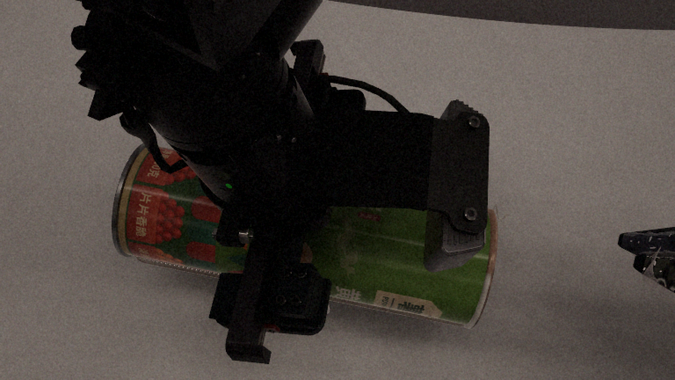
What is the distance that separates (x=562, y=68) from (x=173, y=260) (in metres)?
0.358

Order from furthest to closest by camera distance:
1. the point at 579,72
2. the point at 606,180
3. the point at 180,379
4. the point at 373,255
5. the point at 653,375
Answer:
the point at 579,72 → the point at 606,180 → the point at 653,375 → the point at 180,379 → the point at 373,255

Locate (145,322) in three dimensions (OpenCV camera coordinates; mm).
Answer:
(-122, 84, 387)

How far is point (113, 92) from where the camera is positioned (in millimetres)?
188

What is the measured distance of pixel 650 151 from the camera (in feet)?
1.581

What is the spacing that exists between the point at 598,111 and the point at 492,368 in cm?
23.3

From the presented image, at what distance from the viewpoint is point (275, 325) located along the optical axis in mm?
267

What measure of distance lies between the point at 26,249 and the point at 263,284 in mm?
213

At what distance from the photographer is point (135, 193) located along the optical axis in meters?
0.323

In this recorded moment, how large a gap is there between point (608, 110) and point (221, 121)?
1.275 feet

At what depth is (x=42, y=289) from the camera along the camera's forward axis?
1.277 ft

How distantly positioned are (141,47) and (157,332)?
0.238 meters

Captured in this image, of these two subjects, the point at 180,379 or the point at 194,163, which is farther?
the point at 180,379

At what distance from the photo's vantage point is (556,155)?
18.58 inches

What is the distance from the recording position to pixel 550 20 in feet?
3.169

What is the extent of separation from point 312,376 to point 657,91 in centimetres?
36.9

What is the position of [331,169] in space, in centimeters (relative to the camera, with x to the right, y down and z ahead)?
(-0.2, -0.9, 25.9)

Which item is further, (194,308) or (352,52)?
(352,52)

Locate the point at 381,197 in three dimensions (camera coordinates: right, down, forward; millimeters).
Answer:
(18, 3, 250)

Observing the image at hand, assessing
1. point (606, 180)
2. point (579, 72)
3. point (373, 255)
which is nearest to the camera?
point (373, 255)

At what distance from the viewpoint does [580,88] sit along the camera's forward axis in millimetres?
503

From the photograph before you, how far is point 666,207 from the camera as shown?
0.461m

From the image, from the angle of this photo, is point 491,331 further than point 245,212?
Yes
